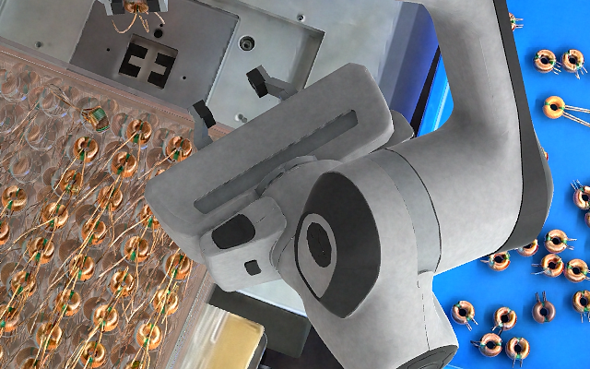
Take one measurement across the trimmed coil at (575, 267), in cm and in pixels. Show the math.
True span ≈ 2.2 cm
Edges: (574, 259), (578, 282)
Apparent span = sqrt((578 - 574)^2 + (282 - 259)^2) = 23 px
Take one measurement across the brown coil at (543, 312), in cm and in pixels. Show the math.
True span ≈ 2.3 cm
Edges: (536, 300), (549, 321)
Apparent span = sqrt((549 - 536)^2 + (321 - 300)^2) = 25 px
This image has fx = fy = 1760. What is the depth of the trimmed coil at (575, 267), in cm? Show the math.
Depth = focal length * true span / apparent span = 1760 * 2.2 / 23 = 168.3 cm
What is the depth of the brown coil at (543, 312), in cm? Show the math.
Depth = focal length * true span / apparent span = 1760 * 2.3 / 25 = 161.9 cm
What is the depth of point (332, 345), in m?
1.269
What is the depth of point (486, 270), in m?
1.659
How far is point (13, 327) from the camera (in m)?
1.420
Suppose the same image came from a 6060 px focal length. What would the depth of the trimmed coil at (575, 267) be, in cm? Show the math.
Depth = focal length * true span / apparent span = 6060 * 2.2 / 23 = 579.7 cm
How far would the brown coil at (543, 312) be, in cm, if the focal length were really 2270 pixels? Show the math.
Depth = focal length * true span / apparent span = 2270 * 2.3 / 25 = 208.8 cm
